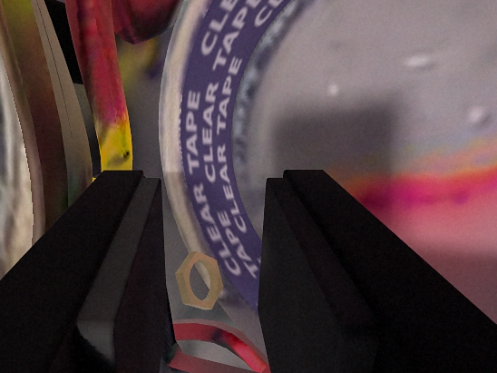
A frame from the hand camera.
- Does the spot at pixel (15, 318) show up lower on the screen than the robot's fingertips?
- Yes.
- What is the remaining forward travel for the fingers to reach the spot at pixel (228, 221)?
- 1.1 inches.
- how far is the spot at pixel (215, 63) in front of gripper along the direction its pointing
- 1.4 inches.
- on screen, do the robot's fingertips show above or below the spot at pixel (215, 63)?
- Below.
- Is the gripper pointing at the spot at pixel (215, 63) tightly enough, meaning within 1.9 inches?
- Yes.
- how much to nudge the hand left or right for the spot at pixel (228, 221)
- Right 0.2 inches.
